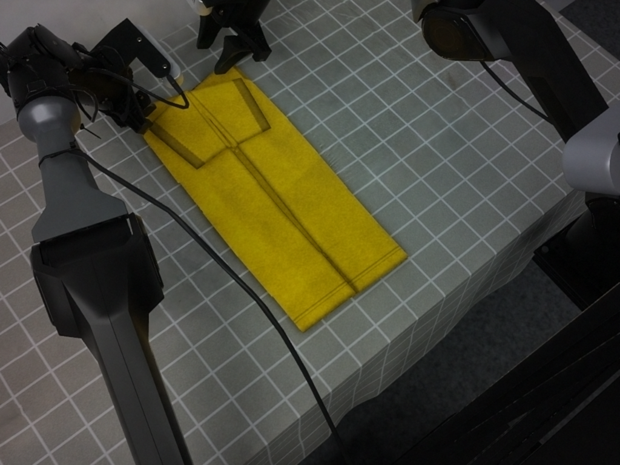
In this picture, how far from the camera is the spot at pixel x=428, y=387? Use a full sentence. As far as I can tell, the spot at pixel x=428, y=387 is 1535 mm from the camera.
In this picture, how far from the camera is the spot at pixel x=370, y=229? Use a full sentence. As far as I can tell, the spot at pixel x=370, y=229 is 857 mm from the camera.
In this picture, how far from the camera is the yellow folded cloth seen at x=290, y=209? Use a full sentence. As far as I can tell, the yellow folded cloth seen at x=290, y=209 is 864 mm from the camera.
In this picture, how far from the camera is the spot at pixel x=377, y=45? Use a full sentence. As far as I can tell, the spot at pixel x=377, y=45 is 1009 mm from the camera.
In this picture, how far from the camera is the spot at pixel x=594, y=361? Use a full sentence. As far as I can tell, the spot at pixel x=594, y=361 is 377 mm from the camera.
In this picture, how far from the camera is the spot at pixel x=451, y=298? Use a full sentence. As far as I can tell, the spot at pixel x=451, y=298 is 865 mm from the camera.
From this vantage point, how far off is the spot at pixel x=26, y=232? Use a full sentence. The depth of the spot at pixel x=26, y=232 is 842 mm.
